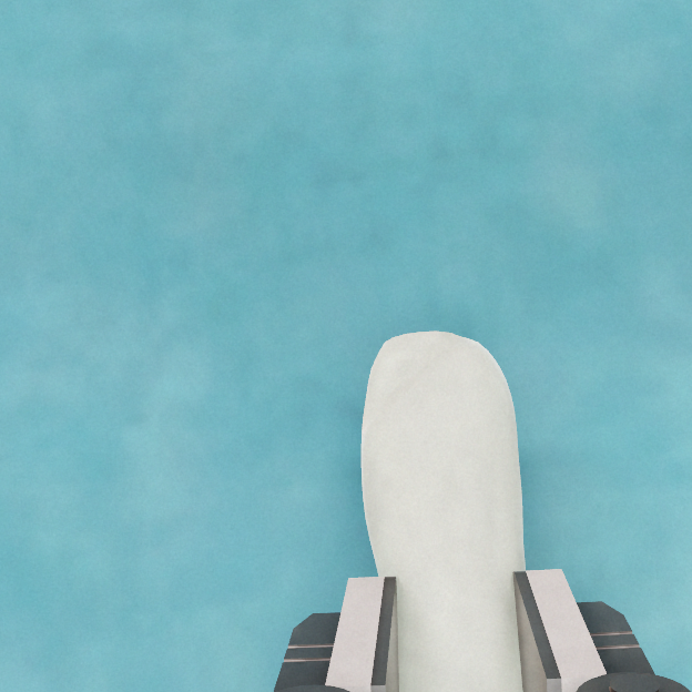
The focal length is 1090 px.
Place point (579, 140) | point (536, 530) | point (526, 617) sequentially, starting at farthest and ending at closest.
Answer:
point (579, 140), point (536, 530), point (526, 617)

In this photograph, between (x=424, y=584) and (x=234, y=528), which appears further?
(x=234, y=528)

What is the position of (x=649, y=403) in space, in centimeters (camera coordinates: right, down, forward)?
(5.8, 1.1, 20.5)

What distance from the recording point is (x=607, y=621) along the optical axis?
0.14m

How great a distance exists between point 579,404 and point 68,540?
0.10 meters

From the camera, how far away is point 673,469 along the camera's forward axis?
0.20 metres

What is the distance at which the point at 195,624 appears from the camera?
0.653 feet

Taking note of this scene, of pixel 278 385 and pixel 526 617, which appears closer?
pixel 526 617

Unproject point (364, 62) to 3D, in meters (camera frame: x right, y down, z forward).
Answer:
(0.004, -0.059, 0.228)

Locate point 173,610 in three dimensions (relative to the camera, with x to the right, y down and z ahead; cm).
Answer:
(-3.1, 4.8, 20.0)

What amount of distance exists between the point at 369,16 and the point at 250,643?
0.13 meters

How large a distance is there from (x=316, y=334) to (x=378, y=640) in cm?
9.1

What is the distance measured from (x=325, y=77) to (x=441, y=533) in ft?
0.37

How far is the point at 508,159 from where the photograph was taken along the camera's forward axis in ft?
0.72

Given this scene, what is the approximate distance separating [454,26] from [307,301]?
0.220ft

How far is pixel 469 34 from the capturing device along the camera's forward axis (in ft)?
0.75

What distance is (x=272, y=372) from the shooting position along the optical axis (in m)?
0.21

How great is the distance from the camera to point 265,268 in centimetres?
21.7

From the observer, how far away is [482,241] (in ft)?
0.71

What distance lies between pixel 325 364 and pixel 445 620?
2.93 inches

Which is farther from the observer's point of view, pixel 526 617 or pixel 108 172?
pixel 108 172

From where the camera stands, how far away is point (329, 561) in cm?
20.1

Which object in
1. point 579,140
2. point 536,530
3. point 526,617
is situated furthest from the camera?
point 579,140
